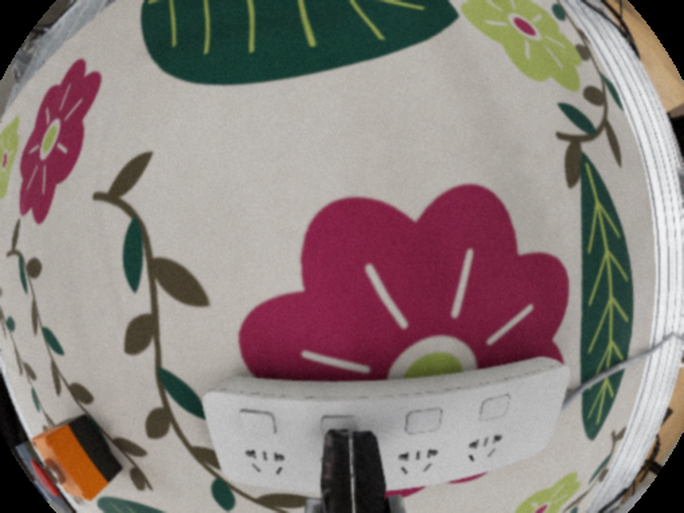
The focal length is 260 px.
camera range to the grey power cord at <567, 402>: 5 inches
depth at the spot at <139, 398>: 6 inches
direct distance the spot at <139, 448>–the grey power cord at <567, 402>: 14 inches
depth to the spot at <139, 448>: 6 inches
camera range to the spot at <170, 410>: 6 inches
